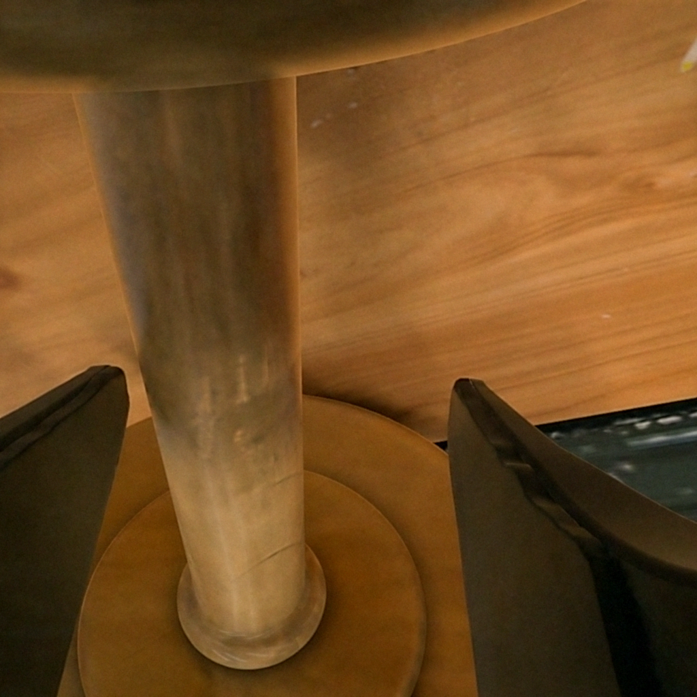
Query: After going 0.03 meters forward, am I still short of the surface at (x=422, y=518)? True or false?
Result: False
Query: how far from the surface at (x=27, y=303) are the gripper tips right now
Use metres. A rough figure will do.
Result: 0.15 meters
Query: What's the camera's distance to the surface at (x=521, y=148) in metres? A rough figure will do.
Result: 0.17 meters
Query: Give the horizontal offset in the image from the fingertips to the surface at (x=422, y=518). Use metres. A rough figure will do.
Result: Right by 0.03 meters
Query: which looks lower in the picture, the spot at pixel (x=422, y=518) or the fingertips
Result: The spot at pixel (x=422, y=518)
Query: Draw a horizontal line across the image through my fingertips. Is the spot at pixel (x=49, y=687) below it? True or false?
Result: True
